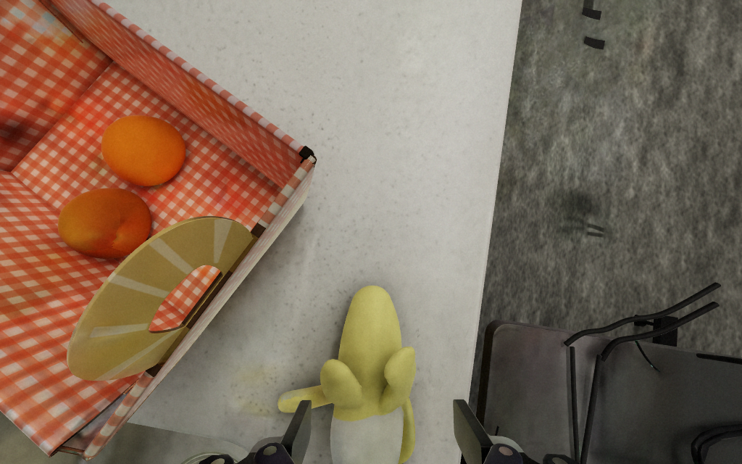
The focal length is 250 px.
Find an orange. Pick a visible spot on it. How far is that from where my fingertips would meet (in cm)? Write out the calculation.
Where the fingertips would meet: pixel (382, 407), depth ≈ 15.7 cm
Orange: pixel (153, 157), depth ≈ 19.2 cm
Forward = object depth − fingertip depth = 19.2 − 15.7 = 3.5 cm
Right of the fingertips ≈ -17.3 cm
Down from the fingertips ≈ -16.7 cm
Total distance = √(forward² + right² + down²) = √(3.5² + (-17.3)² + (-16.7)²) = 24.3 cm
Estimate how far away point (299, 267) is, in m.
0.218
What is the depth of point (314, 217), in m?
0.222
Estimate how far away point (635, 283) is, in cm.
110.2
